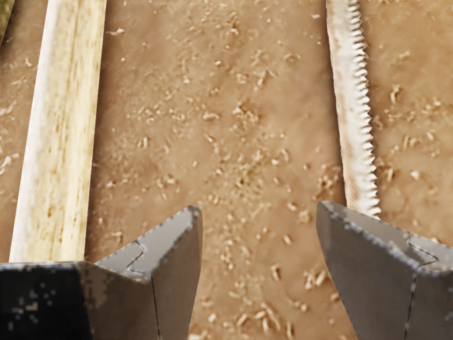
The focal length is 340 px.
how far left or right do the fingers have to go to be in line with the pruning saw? Right: 5.5 cm
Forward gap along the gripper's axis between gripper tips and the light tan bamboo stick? 6.8 cm
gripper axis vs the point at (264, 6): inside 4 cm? No
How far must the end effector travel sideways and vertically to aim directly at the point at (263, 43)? Right: 1.2 cm / up: 5.8 cm
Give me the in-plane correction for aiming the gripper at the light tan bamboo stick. Left: 9.6 cm / up: 1.0 cm
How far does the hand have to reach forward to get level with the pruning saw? 8.6 cm
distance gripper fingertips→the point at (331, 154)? 8.7 cm
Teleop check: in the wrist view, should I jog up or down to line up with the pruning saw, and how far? Up: 3.4 cm
